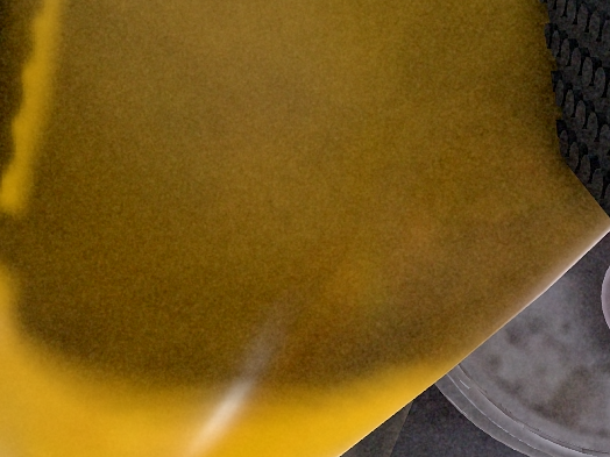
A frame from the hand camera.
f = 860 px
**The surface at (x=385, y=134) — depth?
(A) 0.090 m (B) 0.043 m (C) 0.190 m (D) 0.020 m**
A

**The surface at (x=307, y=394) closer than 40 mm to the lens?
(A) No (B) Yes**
A

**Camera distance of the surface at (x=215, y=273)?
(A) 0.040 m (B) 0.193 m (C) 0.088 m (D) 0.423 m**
C

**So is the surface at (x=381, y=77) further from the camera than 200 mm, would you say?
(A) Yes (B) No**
B

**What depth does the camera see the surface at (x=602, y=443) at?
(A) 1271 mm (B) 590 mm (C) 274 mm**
B

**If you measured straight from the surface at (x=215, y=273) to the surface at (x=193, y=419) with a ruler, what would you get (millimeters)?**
15 mm

